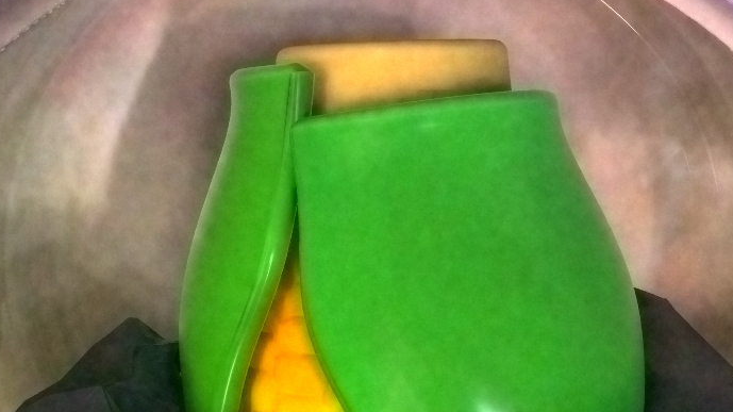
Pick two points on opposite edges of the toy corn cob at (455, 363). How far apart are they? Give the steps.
Physical size ≈ 4.7 cm
Edge pixels: (178, 351), (644, 372)
Size in the image = √((644 - 178)² + (372 - 351)²) = 466 px
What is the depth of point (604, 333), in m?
0.126
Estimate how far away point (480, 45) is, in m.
0.135
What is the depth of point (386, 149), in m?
0.126
